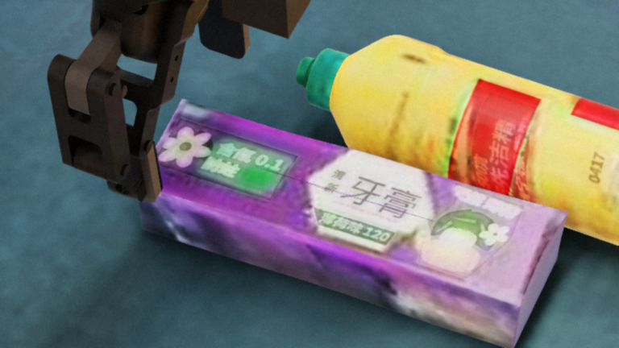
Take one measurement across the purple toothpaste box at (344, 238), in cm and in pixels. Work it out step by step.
Actual size ≈ 6.3 cm
Opposite edges: (329, 288), (371, 154)
Size in the image = √((371 - 329)² + (288 - 154)²) = 140 px
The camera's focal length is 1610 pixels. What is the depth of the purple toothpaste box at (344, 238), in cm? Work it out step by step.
Distance from the camera = focal length × actual size / size in the image = 1610 × 6.3 / 140 = 72.5 cm
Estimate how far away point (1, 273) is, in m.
0.74
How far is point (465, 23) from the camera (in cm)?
82.6
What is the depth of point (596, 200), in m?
0.70
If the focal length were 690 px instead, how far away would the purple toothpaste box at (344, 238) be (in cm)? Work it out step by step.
Distance from the camera = focal length × actual size / size in the image = 690 × 6.3 / 140 = 31.1 cm
